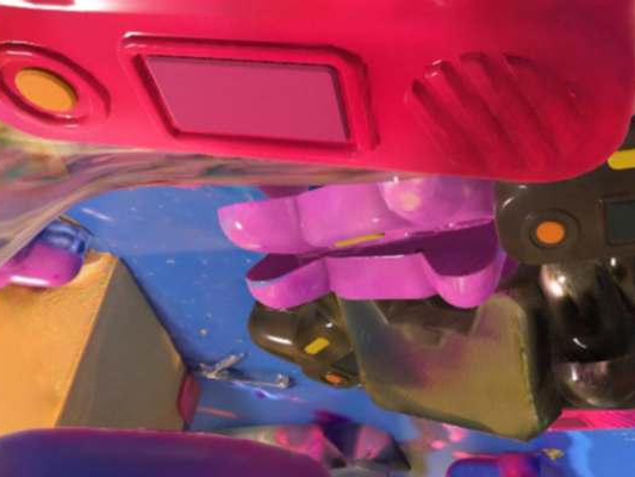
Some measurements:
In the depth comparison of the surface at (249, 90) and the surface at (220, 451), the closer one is the surface at (220, 451).
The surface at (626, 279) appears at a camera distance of 14 inches.
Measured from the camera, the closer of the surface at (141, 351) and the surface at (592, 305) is the surface at (592, 305).
